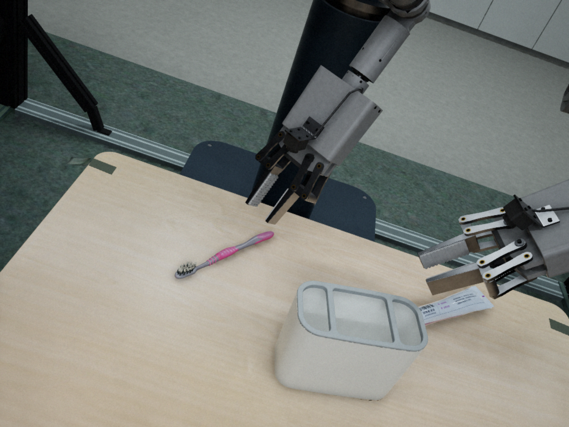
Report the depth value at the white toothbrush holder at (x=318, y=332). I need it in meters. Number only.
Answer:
0.6
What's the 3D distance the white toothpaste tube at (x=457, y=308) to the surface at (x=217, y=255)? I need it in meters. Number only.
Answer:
0.4
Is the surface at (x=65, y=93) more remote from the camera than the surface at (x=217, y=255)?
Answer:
yes
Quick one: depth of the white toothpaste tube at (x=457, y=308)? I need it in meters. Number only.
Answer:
0.8
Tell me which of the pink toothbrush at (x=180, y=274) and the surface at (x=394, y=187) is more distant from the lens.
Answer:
surface at (x=394, y=187)
